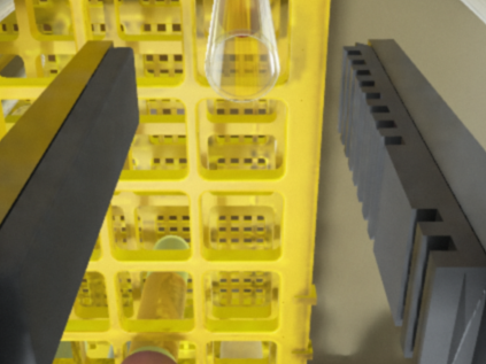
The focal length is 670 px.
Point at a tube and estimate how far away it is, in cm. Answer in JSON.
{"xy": [241, 40], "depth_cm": 14.1}
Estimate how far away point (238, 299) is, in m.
0.231
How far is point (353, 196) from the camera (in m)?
0.212
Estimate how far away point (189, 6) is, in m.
0.119
